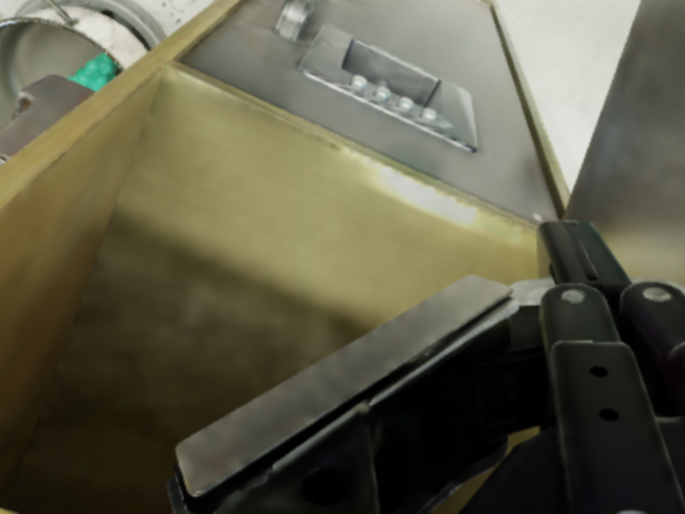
How far sideways must you move the gripper to be aligned with the spot at pixel 43,320?

Left by 23.1 centimeters

If the end effector travels 8 centimeters straight along where it's pointed, does it stop short of the spot at pixel 43,320?

Yep

For a student exercise: find the displacement, in the gripper frame, from the fingertips to the spot at pixel 175,320.

Left by 19.2 centimeters, then down by 15.1 centimeters, then forward by 23.5 centimeters

How far is the spot at pixel 451,260 displaced sideways from the gripper fingers?

Left by 1.9 centimeters

How far ahead of the fingertips, in the direction they point, is the spot at pixel 451,260?

About 22.6 centimeters

Vertical offset of the spot at pixel 43,320 w.r.t. gripper axis, tool frame.

Down by 11.1 centimeters

In the wrist camera's image, what's the vertical gap between the spot at pixel 451,260 and the gripper's pointing direction?

Down by 10.6 centimeters

